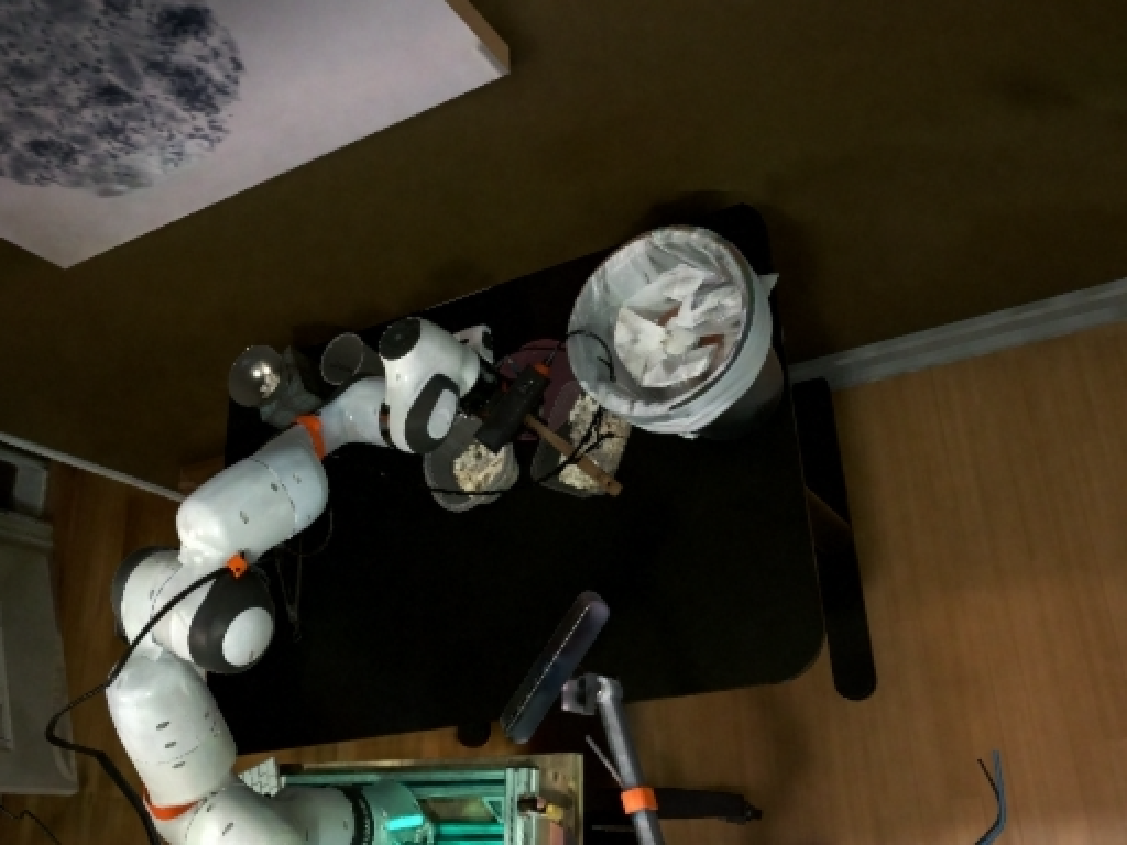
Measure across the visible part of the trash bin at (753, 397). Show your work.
Physical size ≈ 29.4 cm
Edges: (675, 227), (675, 433)
Apparent size = 433 − 227 = 206 px
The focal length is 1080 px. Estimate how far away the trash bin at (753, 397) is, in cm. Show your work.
Distance = focal length × physical size ÷ apparent size = 1080 × 29.4 ÷ 206 = 154.1 cm
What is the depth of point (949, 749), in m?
2.07
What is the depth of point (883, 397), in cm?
236.2
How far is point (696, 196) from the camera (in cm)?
180.5
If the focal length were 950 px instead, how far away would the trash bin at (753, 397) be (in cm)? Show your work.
Distance = focal length × physical size ÷ apparent size = 950 × 29.4 ÷ 206 = 135.6 cm
